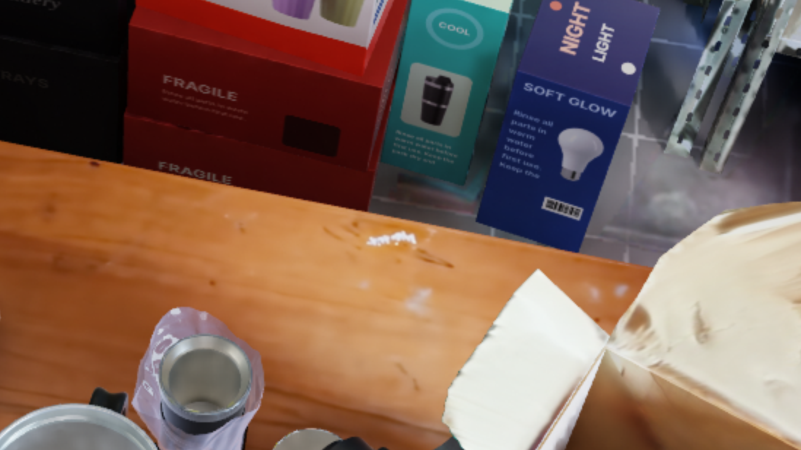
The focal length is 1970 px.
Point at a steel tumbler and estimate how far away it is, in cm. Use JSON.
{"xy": [213, 374], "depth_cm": 150.7}
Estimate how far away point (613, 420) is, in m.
1.434
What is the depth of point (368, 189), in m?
2.800
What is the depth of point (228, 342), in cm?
147.4
